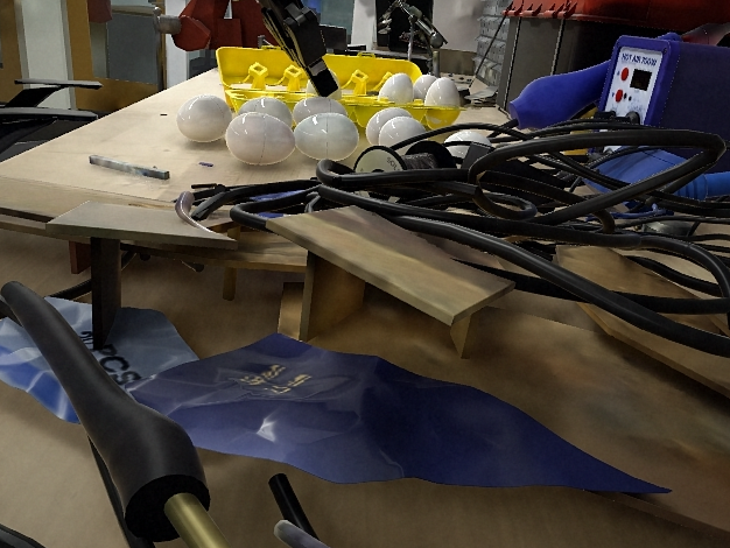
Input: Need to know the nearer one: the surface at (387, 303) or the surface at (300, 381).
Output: The surface at (300, 381).
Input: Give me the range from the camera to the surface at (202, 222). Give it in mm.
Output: ~247 millimetres.
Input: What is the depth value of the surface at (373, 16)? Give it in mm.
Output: ~1648 millimetres.
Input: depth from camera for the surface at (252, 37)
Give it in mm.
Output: ~1197 millimetres.
